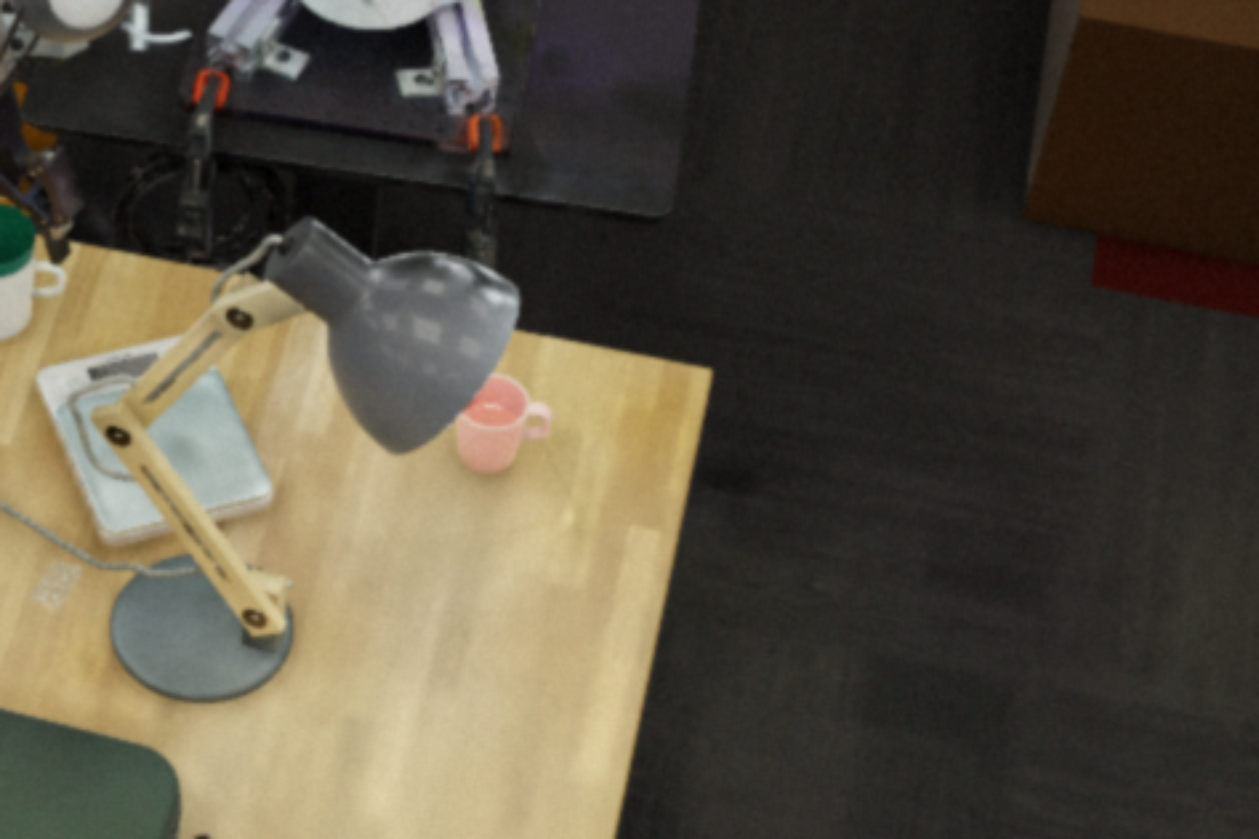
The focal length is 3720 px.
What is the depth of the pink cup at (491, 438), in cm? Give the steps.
True size: about 8.2 cm
Edges: (468, 467), (528, 394)
Apparent size = sqrt((528 - 468)^2 + (467 - 394)^2) = 94 px
Distance from the camera = focal length * true size / apparent size = 3720 * 8.2 / 94 = 324.5 cm
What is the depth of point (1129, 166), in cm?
429.8
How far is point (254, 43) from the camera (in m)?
3.381
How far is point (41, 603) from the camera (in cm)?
303.7
